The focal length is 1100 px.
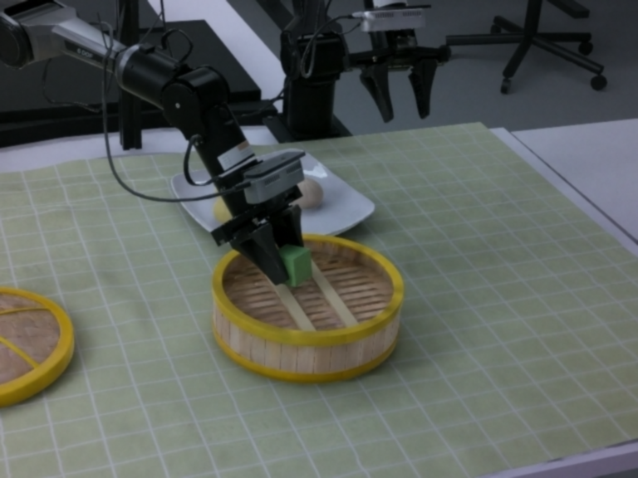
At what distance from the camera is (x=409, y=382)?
1217 mm

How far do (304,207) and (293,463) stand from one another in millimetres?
509

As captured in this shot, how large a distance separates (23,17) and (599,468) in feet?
2.75

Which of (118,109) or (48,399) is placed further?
(118,109)

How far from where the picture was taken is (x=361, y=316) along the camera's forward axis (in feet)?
4.09

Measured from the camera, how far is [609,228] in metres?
1.55

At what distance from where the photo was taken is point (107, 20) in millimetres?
2081

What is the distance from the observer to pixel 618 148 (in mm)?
1789

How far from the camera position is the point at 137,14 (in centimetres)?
164.1

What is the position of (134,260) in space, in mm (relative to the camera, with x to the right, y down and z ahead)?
(-235, 27, 1404)

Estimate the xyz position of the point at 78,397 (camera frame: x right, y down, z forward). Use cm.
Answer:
(-25.4, 16.7, 116.1)

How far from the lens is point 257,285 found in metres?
1.29

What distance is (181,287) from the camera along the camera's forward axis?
1356 mm

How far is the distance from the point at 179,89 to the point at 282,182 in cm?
16.0

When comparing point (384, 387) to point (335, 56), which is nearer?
point (384, 387)

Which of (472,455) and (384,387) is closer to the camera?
(472,455)

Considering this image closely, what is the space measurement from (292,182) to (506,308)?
0.34m

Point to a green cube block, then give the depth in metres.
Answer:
(293, 261), 1.243 metres
